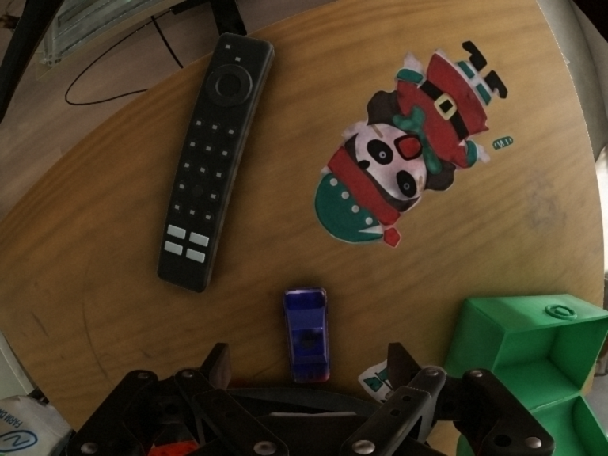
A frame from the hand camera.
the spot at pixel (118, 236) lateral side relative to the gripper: left
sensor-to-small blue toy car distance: 17.0 cm
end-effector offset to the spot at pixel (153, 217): 9.7 cm left, then 7.7 cm up, then 1.1 cm forward
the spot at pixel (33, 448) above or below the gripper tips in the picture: below
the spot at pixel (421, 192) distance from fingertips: 11.6 cm
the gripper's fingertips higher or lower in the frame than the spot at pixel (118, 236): lower
